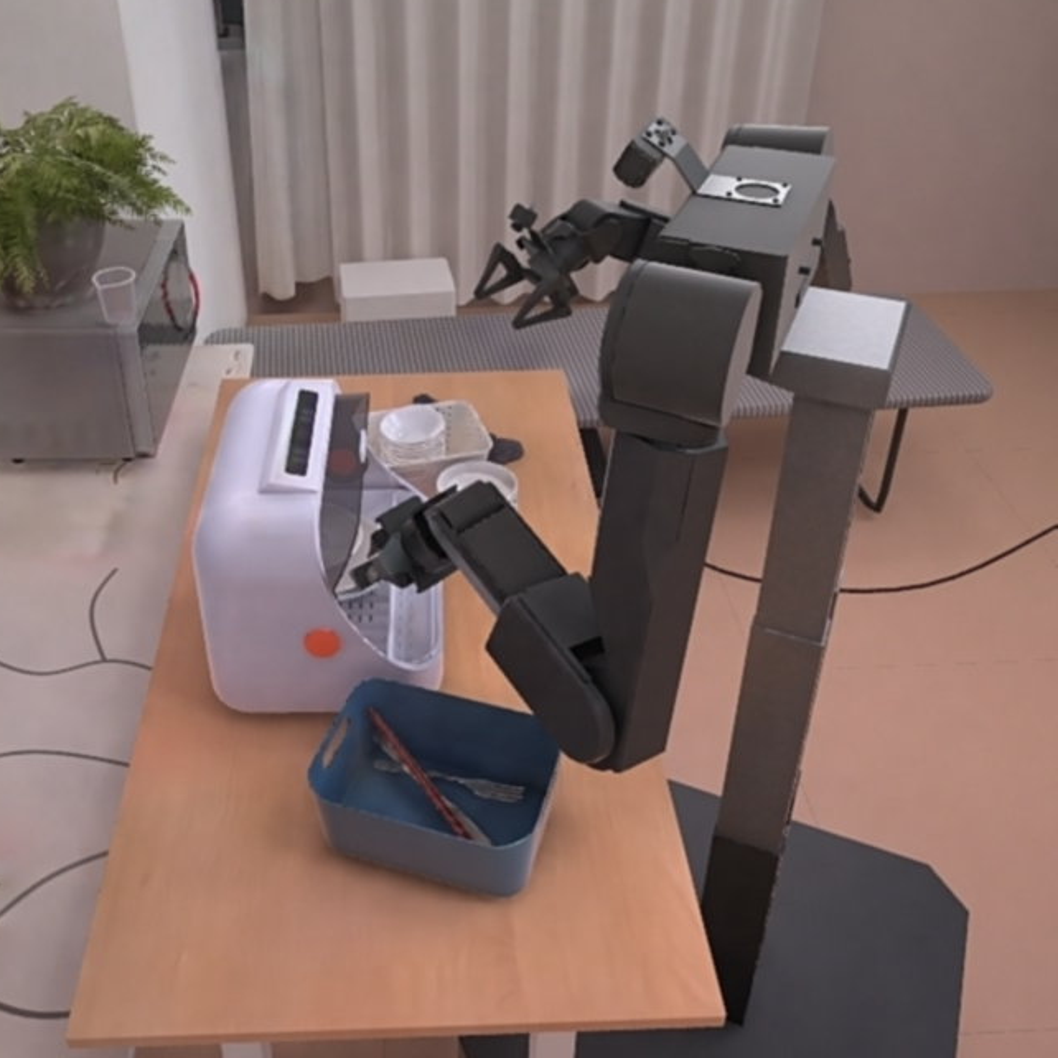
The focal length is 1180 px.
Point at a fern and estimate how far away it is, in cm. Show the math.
Pixel: (32, 196)
Edges: (16, 306), (107, 113)
Size in pixels = sqrt((107 - 16)^2 + (306 - 113)^2) = 213 px
True size: about 34.0 cm
Depth = focal length * true size / size in pixels = 1180 * 34.0 / 213 = 188.4 cm
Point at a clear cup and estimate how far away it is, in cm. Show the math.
Pixel: (114, 304)
Edges: (113, 268), (115, 324)
Size in pixels = sqrt((115 - 113)^2 + (324 - 268)^2) = 56 px
True size: about 9.1 cm
Depth = focal length * true size / size in pixels = 1180 * 9.1 / 56 = 191.8 cm
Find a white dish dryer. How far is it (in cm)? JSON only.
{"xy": [279, 638], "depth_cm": 132.0}
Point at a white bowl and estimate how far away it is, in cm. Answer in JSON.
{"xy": [422, 426], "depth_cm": 177.7}
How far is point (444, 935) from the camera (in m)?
1.159
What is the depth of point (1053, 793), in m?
2.231
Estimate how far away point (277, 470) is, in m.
1.316
